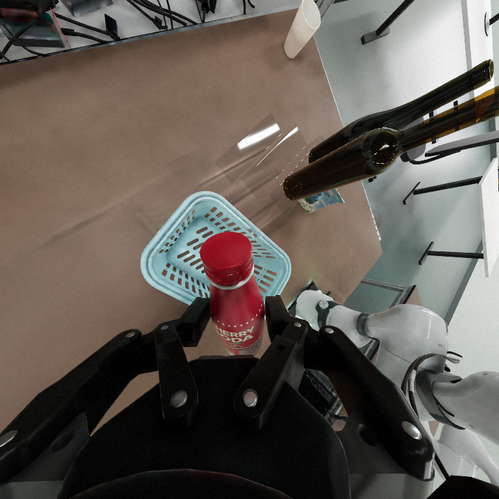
the light blue plastic basket at pixel (154, 259) ahead of fingertips along the approach axis (cm) = 13.7
sideways alignment to the light blue plastic basket at pixel (154, 259) (cm) = 17.6 left
